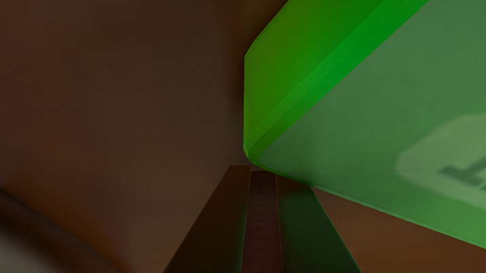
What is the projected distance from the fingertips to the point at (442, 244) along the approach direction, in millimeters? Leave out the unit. 44
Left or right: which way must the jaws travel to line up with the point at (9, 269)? left
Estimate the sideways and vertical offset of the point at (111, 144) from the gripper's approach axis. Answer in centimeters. left by 3.2, up by 1.4
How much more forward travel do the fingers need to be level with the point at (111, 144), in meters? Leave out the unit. 0.010
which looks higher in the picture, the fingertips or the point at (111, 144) The point at (111, 144).
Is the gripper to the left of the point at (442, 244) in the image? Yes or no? Yes.
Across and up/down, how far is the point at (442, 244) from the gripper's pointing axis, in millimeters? right by 49, down by 19
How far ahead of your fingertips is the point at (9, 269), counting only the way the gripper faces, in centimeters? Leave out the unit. 1.9
